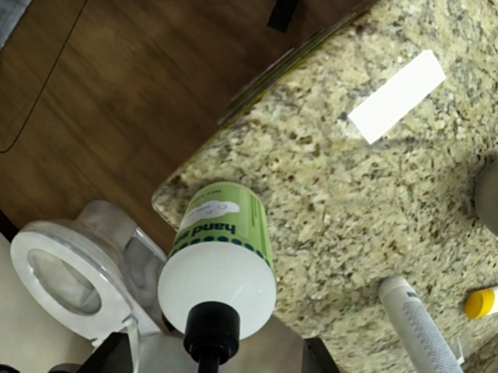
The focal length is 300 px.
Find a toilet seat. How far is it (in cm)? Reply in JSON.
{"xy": [94, 329], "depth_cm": 86.9}
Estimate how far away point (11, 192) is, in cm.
115.4
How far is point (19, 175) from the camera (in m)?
1.12
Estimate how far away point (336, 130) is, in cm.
23.8
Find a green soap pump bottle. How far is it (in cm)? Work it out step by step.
Pixel: (236, 240)
Edges: (169, 253), (272, 265)
Apparent size = √((272 - 169)² + (265 - 253)²) = 104 px
Physical size ≈ 5.8 cm
Distance from the camera = focal length · physical size / apparent size = 300 · 5.8 / 104 = 16.7 cm
